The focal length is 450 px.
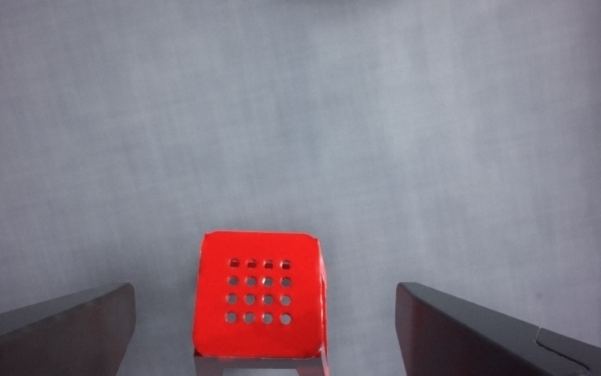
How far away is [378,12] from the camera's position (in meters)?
0.123

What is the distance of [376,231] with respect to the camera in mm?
131

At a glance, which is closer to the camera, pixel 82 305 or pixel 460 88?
pixel 82 305

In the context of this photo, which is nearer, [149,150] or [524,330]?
[524,330]

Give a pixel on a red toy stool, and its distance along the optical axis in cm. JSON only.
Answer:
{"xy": [226, 352], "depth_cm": 8.3}

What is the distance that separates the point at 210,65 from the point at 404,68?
54 millimetres

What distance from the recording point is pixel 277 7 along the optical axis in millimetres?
122

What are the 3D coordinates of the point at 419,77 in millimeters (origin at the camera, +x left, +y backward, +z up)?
(-33, -125, 31)

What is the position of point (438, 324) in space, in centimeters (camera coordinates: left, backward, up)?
(-2.2, -7.0, -2.1)

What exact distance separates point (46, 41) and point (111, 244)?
59 millimetres

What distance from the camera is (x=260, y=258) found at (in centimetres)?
9.2

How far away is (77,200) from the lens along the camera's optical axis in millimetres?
130

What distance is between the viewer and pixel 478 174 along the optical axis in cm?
12.9

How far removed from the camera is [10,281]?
0.437ft

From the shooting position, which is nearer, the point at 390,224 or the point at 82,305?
the point at 82,305

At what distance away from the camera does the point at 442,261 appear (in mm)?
132

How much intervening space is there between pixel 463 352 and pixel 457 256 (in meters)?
0.073
